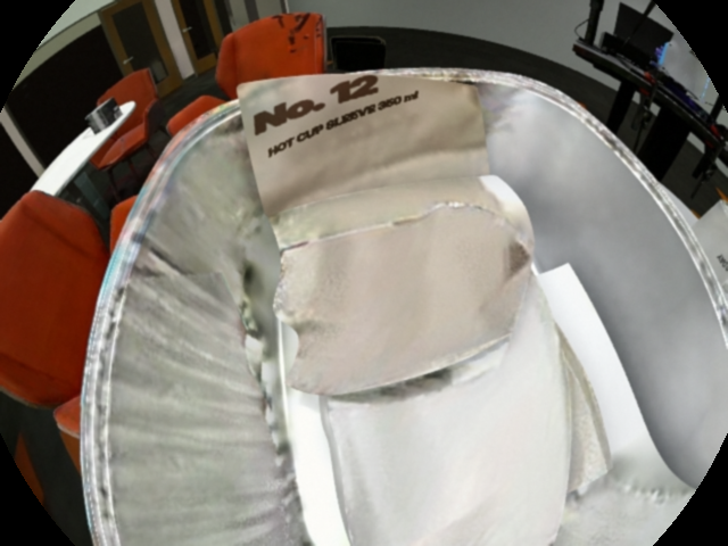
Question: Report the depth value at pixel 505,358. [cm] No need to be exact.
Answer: 11

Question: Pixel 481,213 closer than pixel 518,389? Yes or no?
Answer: no

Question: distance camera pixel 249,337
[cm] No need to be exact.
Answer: 14

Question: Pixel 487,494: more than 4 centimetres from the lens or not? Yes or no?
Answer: yes

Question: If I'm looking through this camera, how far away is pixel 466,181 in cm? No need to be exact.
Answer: 16

